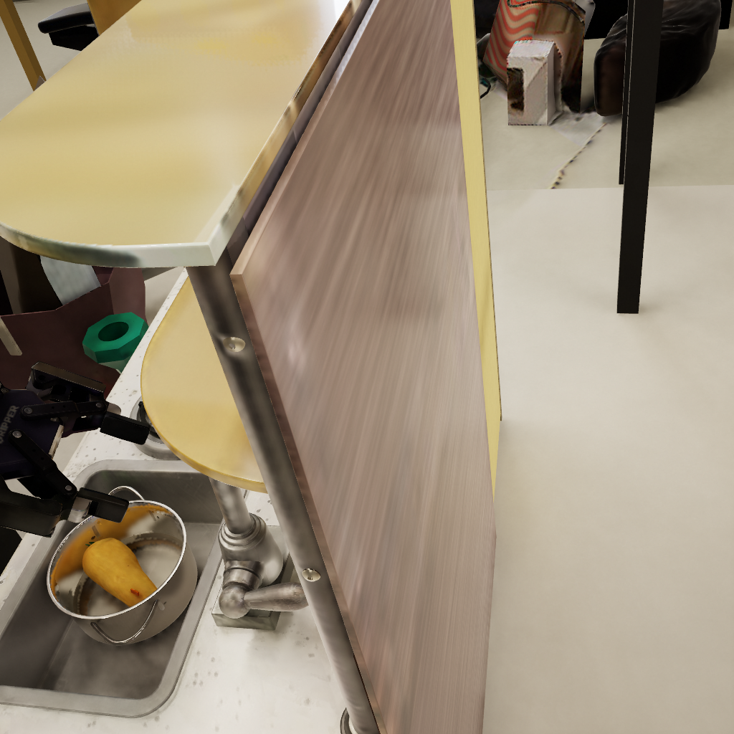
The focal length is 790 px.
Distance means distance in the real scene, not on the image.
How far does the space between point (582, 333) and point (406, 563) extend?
4.072ft

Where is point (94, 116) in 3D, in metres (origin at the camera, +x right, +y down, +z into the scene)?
(-0.128, -0.118, 0.371)

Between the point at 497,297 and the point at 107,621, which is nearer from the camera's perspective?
the point at 107,621

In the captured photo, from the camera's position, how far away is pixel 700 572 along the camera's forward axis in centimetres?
123.5

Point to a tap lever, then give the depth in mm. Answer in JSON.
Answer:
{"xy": [292, 597], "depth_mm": 582}

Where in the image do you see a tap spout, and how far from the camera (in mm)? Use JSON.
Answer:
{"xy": [236, 506], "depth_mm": 594}

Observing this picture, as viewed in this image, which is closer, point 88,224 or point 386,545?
point 88,224

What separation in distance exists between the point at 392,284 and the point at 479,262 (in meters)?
0.65

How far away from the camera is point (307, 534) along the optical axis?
400 mm

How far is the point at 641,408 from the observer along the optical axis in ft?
4.97

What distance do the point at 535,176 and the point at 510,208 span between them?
0.583ft

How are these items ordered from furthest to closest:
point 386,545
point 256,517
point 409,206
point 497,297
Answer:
point 497,297, point 256,517, point 409,206, point 386,545

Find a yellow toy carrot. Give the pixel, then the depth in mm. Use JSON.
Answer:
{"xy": [102, 560], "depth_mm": 744}

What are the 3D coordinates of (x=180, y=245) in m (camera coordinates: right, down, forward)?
(-0.063, -0.041, 0.267)

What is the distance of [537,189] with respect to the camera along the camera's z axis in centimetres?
218.5

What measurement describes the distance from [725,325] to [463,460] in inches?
39.91

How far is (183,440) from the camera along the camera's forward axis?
0.45m

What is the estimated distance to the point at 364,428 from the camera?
43.9 cm

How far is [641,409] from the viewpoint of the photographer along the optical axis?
4.958 feet

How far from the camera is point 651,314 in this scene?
1715 mm
